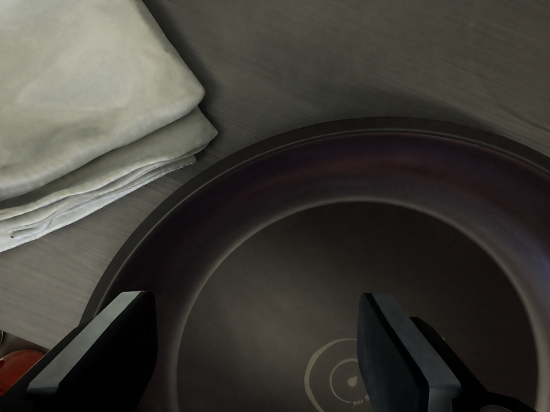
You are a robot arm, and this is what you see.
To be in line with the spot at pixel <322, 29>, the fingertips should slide 3.4 cm right.
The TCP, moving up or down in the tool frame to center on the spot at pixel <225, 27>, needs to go 11.3 cm up.
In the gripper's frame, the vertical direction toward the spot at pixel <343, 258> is down.
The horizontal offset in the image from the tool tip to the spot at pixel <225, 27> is 2.6 cm left.
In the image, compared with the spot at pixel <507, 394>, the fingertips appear higher.
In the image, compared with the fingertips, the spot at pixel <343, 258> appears higher.
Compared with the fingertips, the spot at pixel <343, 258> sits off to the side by 4.7 cm right.
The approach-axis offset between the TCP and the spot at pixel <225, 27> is 14.9 cm.
